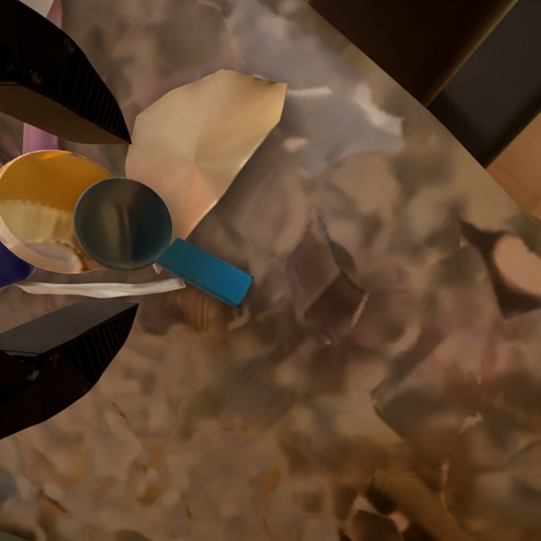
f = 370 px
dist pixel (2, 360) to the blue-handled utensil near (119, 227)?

4.2 inches

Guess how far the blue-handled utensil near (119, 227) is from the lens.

7.6 inches

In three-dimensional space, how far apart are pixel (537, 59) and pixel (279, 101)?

24.5 inches

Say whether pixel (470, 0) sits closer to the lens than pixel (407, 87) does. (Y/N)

Y

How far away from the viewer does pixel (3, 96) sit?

4.4 inches

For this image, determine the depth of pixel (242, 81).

7.3 inches

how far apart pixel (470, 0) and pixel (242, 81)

6.2 inches

